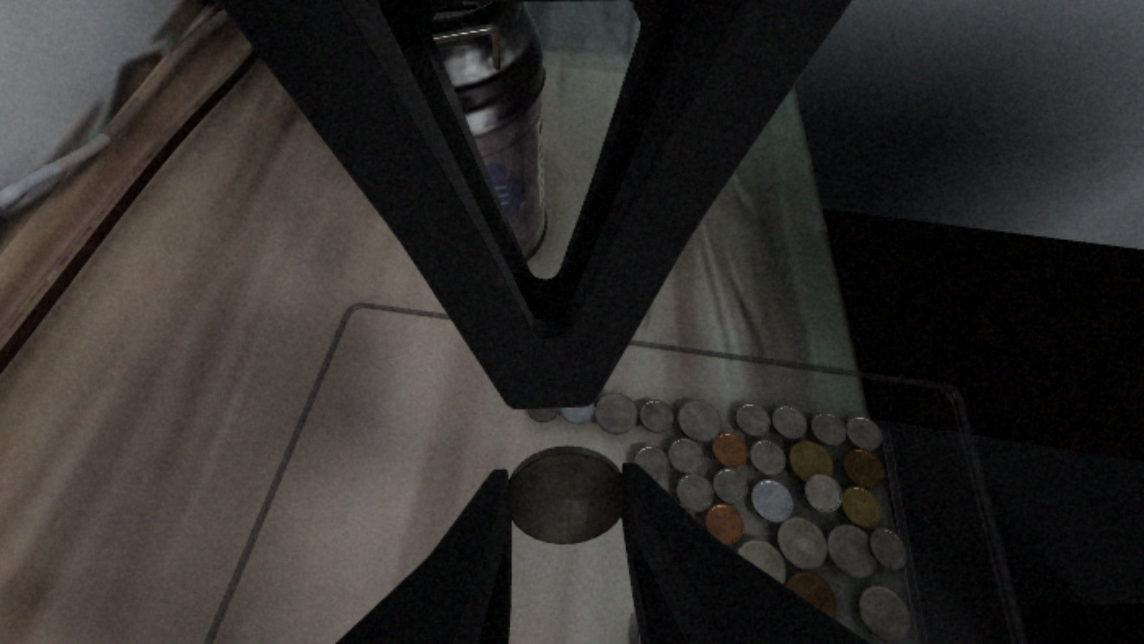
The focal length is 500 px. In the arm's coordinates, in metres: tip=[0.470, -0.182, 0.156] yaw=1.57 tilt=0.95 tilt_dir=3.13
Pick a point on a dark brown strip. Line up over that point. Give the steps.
Dark brown strip: pixel (114, 214)
Where the gripper would land: (558, 555)
Gap right in the image ≈ -0.277 m
Gap up in the image ≈ 0.215 m
Image right, in the arm's axes = (cos(yaw), sin(yaw)) = (cos(1.57), sin(1.57)) = (0.001, 1.000)
Image up, in the arm's axes = (-sin(yaw), cos(yaw)) = (-1.000, 0.001)
Move = gap right · image right + gap up · image up = -0.277 · (0.001, 1.000) + 0.215 · (-1.000, 0.001) = (-0.215, -0.277) m
Target = tip + move = (0.470, -0.182) + (-0.215, -0.277) = (0.255, -0.459) m
Distance to move = √((-0.215)² + (-0.277)²) = 0.351 m
Lined up already (within 0.02 m)? 0.351 ≥ 0.02, so no
